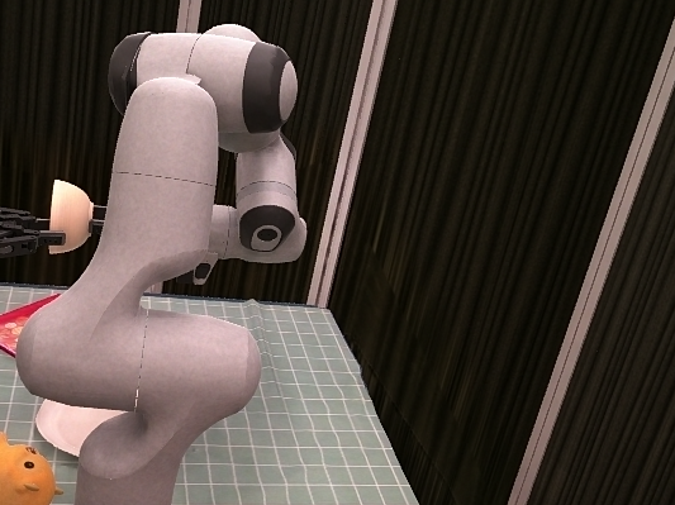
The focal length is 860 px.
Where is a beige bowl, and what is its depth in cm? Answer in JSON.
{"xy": [65, 217], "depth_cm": 131.8}
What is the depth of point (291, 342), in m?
1.737
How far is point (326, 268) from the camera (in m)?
1.999
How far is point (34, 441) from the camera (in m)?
1.314
